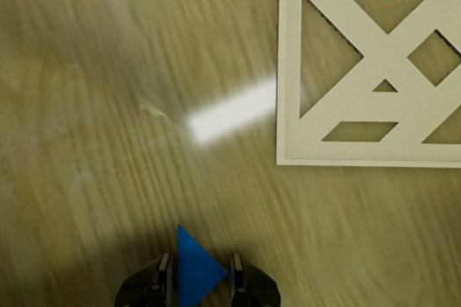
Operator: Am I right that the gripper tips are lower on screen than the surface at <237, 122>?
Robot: yes
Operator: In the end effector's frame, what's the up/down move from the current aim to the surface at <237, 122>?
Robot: up 9.1 centimeters
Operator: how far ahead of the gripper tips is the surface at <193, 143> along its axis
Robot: 0.5 centimeters
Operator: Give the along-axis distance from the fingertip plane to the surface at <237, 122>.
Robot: 0.5 centimeters
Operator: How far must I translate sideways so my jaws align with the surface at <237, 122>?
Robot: right 2.2 centimeters
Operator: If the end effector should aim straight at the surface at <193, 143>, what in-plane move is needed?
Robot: left 0.5 centimeters and up 7.8 centimeters
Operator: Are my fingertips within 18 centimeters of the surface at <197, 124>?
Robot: yes
